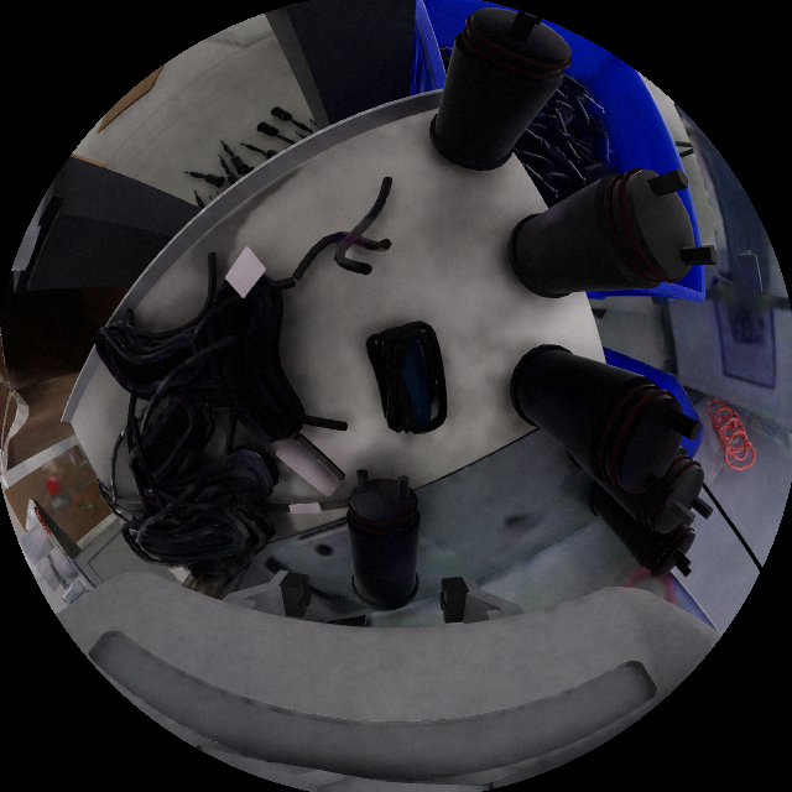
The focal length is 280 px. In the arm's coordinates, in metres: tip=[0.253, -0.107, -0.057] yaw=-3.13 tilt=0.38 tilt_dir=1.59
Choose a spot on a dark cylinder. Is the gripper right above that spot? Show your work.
Dark cylinder: at (379, 537)
Where the gripper would land: (376, 564)
Error right in the image ≈ 0.002 m
Error up in the image ≈ 0.019 m
Image right, in the arm's axes = (cos(yaw), sin(yaw)) = (cos(-3.13), sin(-3.13)) = (-1.000, -0.012)
Image up, in the arm's axes = (-sin(yaw), cos(yaw)) = (0.012, -1.000)
Move = error right * image right + error up * image up = 0.002 * (-1.000, -0.012) + 0.019 * (0.012, -1.000) = (-0.002, -0.019) m
Goal = tip + move = (0.253, -0.107) + (-0.002, -0.019) = (0.251, -0.126) m
Distance to move = sqrt((-0.002)^2 + (-0.019)^2) = 0.019 m
Lined up (within 0.02 m)? 0.019 < 0.02, so yes
